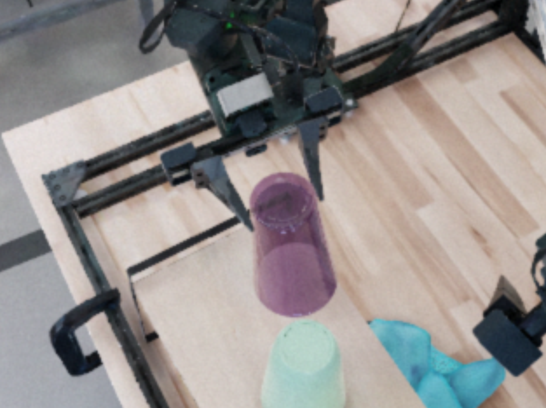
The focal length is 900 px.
(1) What's the purple cup at pixel (286, 272)'s width? Answer in cm.
Solution: approximately 7.5cm
(2) How far would I have to move to get from the green cup at pixel (307, 361) to the purple cup at pixel (286, 272) in a straight line? Answer in cm.
Solution: approximately 9.8cm
(3) what is distance of the purple cup at pixel (286, 272) to the camera
Answer in cm.
Solution: approximately 86.6cm
